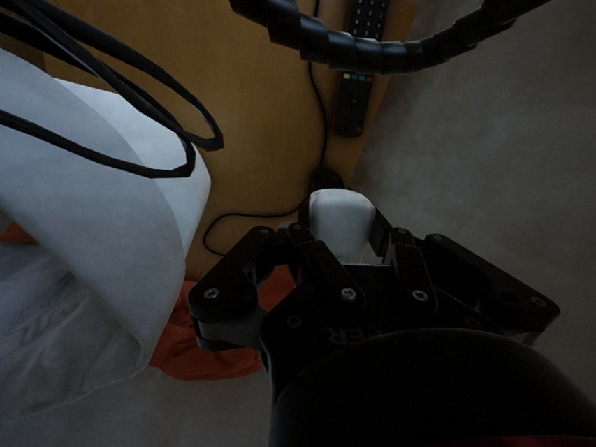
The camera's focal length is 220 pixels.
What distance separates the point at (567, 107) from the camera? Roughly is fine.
approx. 15 cm

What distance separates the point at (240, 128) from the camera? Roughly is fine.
approx. 35 cm

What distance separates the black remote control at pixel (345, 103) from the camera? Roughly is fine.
approx. 32 cm

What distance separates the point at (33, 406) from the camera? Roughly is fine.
approx. 16 cm

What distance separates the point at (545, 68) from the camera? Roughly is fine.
approx. 17 cm

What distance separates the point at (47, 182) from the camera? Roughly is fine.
approx. 10 cm

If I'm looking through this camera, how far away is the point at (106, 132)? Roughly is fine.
approx. 13 cm

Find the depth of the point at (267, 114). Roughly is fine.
approx. 34 cm

